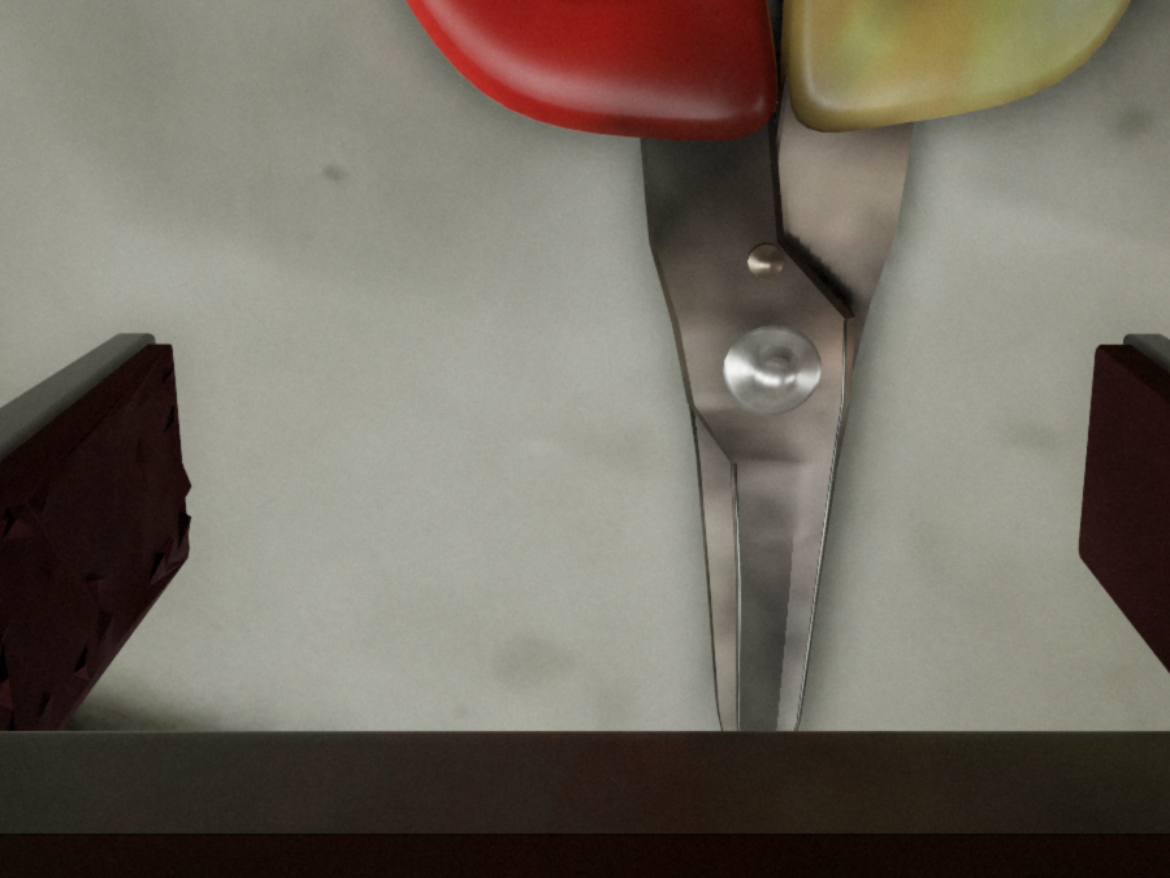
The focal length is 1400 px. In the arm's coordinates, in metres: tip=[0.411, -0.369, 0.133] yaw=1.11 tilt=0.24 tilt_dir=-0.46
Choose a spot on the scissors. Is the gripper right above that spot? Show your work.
Scissors: at (874, 33)
Where the gripper would land: (635, 285)
Gap right in the picture ≈ 0.023 m
Gap up in the picture ≈ 0.032 m
Picture right, in the arm's axes = (cos(yaw), sin(yaw)) = (cos(1.11), sin(1.11)) = (0.445, 0.896)
Picture up, in the arm's axes = (-sin(yaw), cos(yaw)) = (-0.896, 0.445)
Move = gap right * picture right + gap up * picture up = 0.023 * (0.445, 0.896) + 0.032 * (-0.896, 0.445) = (-0.018, 0.035) m
New position = tip + move = (0.411, -0.369) + (-0.018, 0.035) = (0.393, -0.334) m
Distance to move = sqrt((-0.018)^2 + 0.035^2) = 0.039 m
Lined up (within 0.02 m)? 0.039 >= 0.02, so no
